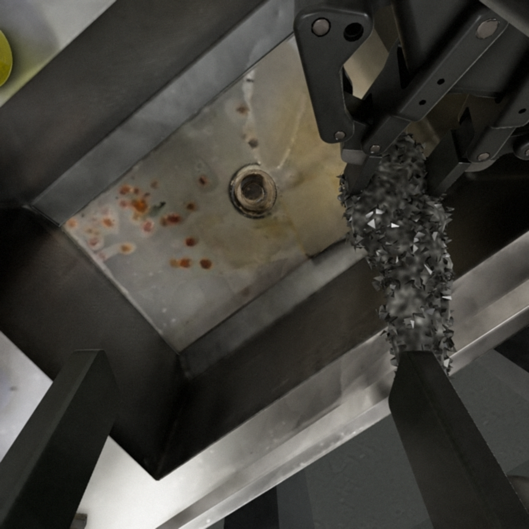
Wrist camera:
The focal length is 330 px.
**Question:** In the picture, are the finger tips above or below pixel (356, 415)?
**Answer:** Above

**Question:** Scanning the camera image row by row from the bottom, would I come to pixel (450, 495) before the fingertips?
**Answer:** Yes

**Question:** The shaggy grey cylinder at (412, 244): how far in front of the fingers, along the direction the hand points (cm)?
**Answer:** 7.6 cm

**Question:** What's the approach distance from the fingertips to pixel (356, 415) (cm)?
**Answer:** 14.6 cm

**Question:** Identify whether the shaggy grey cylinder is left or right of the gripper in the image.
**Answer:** Right

